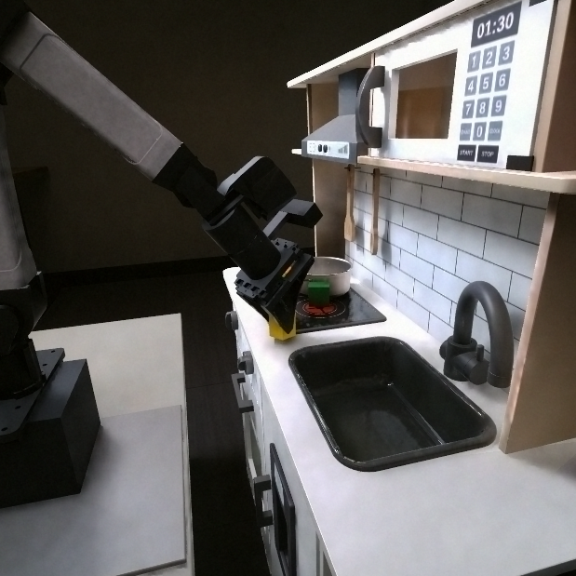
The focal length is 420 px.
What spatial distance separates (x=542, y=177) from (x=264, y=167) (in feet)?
1.024

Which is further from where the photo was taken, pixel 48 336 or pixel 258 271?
pixel 48 336

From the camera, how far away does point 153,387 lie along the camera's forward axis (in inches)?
29.63

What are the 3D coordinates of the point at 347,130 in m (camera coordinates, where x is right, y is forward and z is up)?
(0.091, 0.637, 0.241)

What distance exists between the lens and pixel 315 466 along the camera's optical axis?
397mm

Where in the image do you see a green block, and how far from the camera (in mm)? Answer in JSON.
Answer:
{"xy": [321, 292], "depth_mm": 742}

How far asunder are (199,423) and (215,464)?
0.193 meters

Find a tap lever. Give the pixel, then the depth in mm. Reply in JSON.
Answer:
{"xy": [478, 367], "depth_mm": 489}

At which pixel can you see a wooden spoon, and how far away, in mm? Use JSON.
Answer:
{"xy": [376, 172], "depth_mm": 703}

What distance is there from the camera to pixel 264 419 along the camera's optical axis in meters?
0.631

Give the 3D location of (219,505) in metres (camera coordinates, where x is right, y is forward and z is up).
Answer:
(-0.169, 1.027, -0.535)

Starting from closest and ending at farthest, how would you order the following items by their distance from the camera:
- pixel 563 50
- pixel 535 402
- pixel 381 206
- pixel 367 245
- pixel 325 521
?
pixel 563 50 < pixel 325 521 < pixel 535 402 < pixel 381 206 < pixel 367 245

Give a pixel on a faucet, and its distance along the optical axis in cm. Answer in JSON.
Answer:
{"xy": [448, 349], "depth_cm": 52.4}

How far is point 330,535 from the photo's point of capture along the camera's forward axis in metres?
0.329

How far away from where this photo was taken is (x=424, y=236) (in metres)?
0.627

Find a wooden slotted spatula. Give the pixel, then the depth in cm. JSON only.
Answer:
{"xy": [350, 218], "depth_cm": 83.9}

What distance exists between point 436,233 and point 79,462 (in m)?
0.570

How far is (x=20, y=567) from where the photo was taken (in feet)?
1.429

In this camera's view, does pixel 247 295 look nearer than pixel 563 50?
No

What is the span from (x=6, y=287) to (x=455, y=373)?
0.536m

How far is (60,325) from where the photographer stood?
6.755 ft

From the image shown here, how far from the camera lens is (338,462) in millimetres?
401

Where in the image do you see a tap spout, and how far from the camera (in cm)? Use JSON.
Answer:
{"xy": [489, 304], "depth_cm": 41.4}
